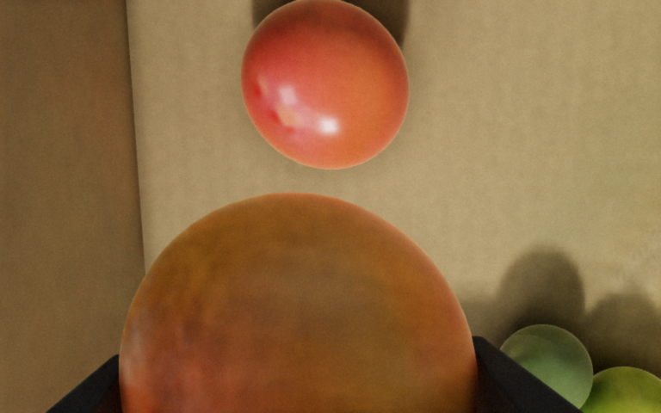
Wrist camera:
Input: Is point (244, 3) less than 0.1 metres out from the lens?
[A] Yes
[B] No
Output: [B]
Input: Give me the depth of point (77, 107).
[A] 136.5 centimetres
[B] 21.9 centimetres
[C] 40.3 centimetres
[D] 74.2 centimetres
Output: [B]
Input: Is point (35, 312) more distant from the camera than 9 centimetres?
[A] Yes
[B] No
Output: [A]
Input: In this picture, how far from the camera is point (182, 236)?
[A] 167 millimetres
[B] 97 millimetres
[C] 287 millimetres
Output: [B]
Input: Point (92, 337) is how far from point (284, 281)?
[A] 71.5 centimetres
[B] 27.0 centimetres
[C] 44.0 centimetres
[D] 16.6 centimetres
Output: [D]
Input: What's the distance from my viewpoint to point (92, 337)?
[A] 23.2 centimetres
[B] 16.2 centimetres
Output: [A]
